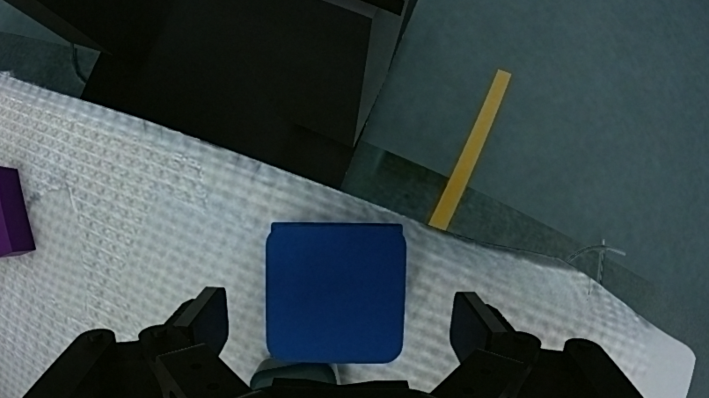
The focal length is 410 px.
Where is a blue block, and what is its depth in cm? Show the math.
Position in the image: (328, 284)
Edge pixels: (336, 222), (336, 363)
Apparent span = 363 - 222 = 141 px
Actual span ≈ 6.2 cm
Distance = focal length * actual span / apparent span = 410 * 6.2 / 141 = 18.0 cm
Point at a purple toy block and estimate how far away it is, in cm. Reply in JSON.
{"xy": [3, 191], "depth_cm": 22.0}
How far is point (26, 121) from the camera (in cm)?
23.7
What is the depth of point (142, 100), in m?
0.81
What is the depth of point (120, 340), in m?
0.24
